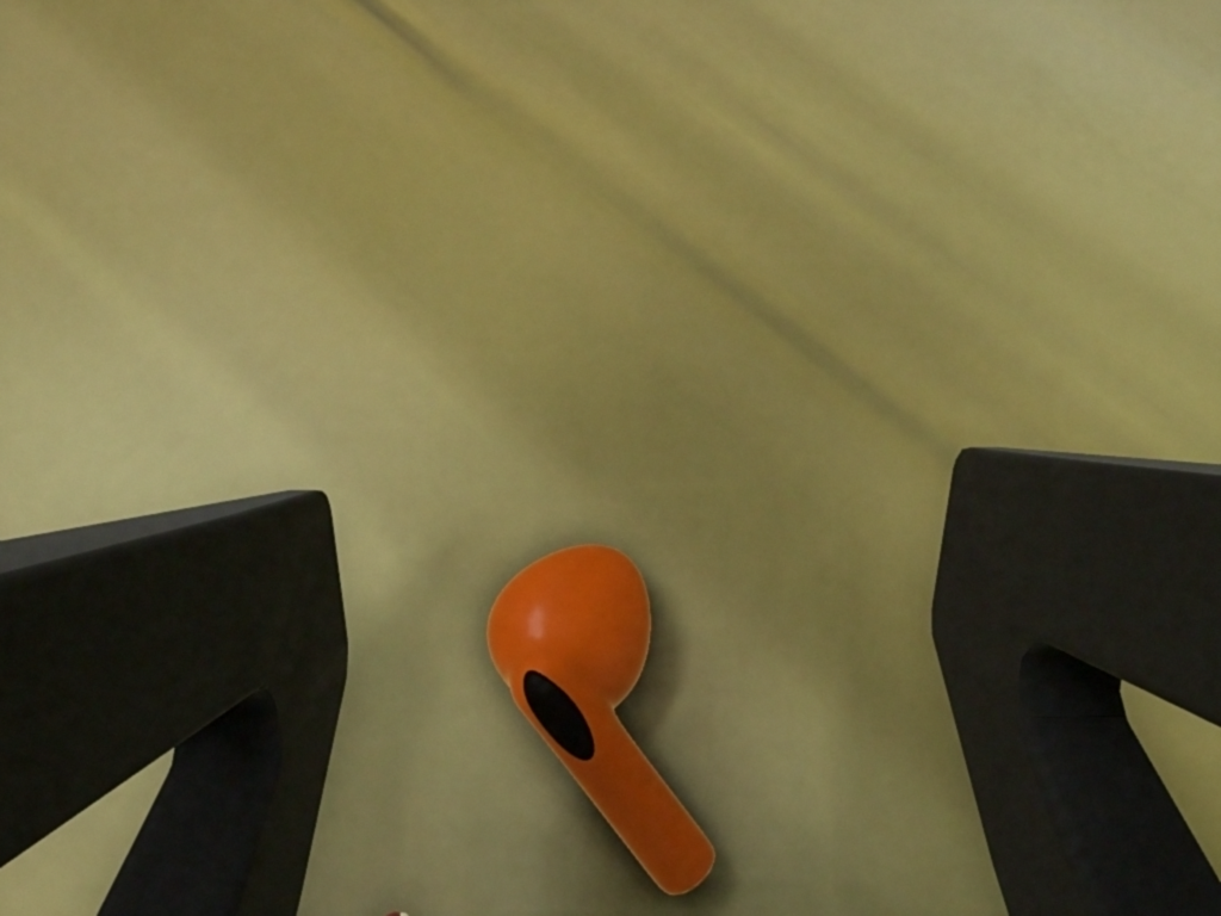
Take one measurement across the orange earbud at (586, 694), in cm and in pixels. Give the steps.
Actual span ~ 2.8 cm
Opposite edges: (550, 553), (626, 845)
Span in pixels = sqrt((626 - 550)**2 + (845 - 553)**2) = 302 px
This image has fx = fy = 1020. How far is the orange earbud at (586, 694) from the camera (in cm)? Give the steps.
Depth = focal length * actual span / span in pixels = 1020 * 2.8 / 302 = 9.5 cm
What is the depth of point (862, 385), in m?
0.116
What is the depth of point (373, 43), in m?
0.133
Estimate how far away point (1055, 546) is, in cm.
5.2
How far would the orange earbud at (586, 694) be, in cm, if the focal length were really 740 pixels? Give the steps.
Depth = focal length * actual span / span in pixels = 740 * 2.8 / 302 = 6.9 cm
